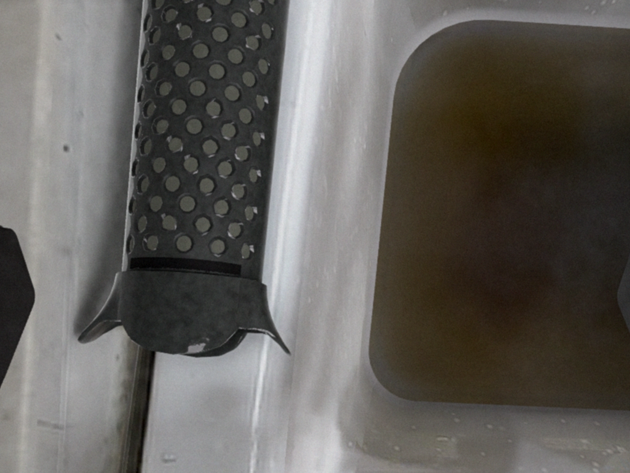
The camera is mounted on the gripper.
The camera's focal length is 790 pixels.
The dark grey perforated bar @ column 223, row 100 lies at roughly 233 millimeters from the camera.
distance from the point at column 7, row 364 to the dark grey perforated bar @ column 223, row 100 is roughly 152 millimeters
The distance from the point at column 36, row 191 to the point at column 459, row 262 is 285 millimeters.
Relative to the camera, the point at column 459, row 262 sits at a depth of 458 millimeters.
